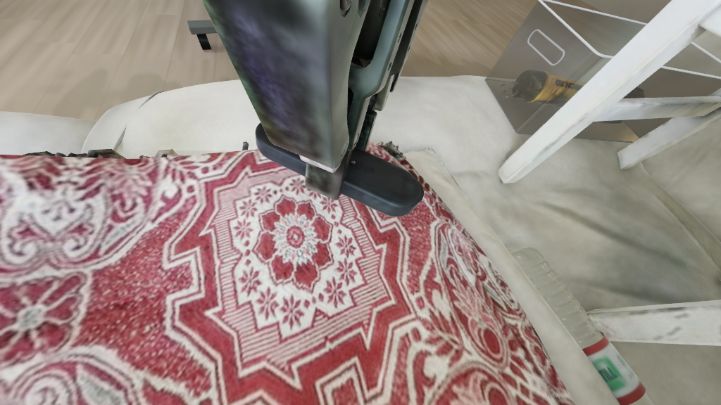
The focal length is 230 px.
> Tell me which of the white wooden chair at pixel (644, 62) and the black remote at pixel (392, 188) is more distant from the lens. Reply in plain English.
Looks like the white wooden chair.
> Based on this photo, what's the distance between the white wooden chair at pixel (644, 62) and the clear plastic water bottle at pixel (633, 388)? Reply in plain English.
It comes to 29.0 centimetres.
> the depth at the clear plastic water bottle at pixel (633, 388)? Reply in plain English.
It's roughly 18.9 centimetres from the lens.
> Which is the far one, the spot at pixel (555, 118) or the spot at pixel (62, 53)? Reply in plain English.
The spot at pixel (62, 53), it's more distant.
> Out of the spot at pixel (60, 121) and the spot at pixel (522, 386), which one is the farther away? Reply in plain English.
The spot at pixel (60, 121), it's more distant.
> camera to the spot at pixel (88, 53) longer than camera to the spot at pixel (378, 233)? Answer yes or no.
Yes.
> Is distance camera to the spot at pixel (500, 204) smaller than 20 centimetres? Answer yes or no.
No.
> How far from the spot at pixel (60, 121) is the spot at pixel (88, 53)? Reply in plain English.
118.1 centimetres
